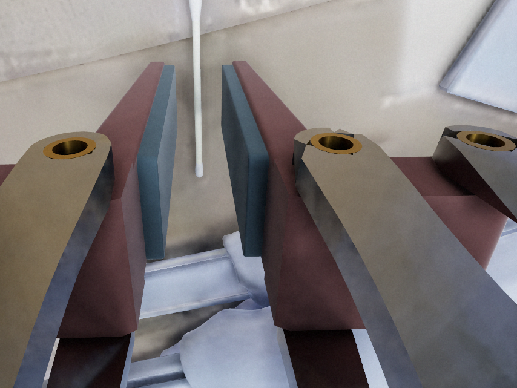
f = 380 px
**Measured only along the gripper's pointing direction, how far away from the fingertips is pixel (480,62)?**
0.9 cm.

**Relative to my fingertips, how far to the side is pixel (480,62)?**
Right 8.8 cm.

